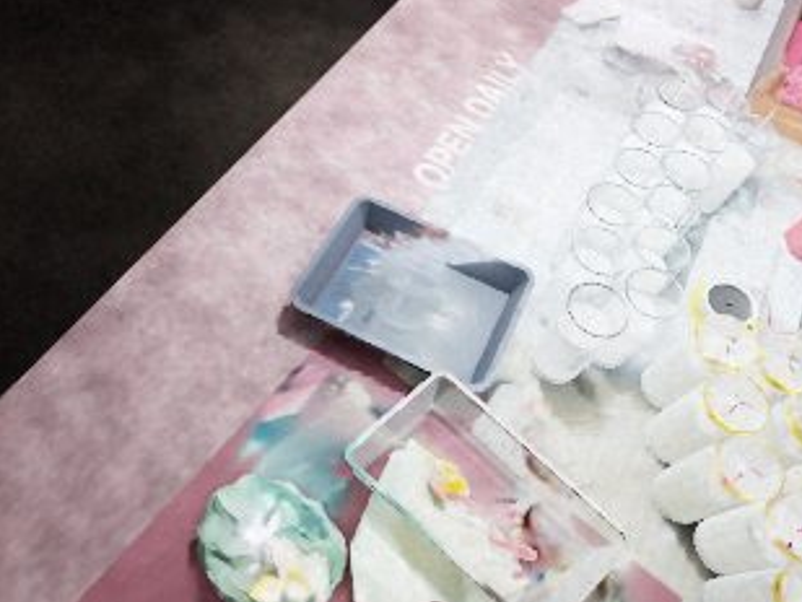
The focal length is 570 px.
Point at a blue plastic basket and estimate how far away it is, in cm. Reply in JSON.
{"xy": [380, 255], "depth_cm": 90.7}
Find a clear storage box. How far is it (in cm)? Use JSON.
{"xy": [567, 504], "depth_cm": 72.2}
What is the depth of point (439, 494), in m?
0.725
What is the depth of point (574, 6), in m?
1.255
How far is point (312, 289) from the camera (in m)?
0.837
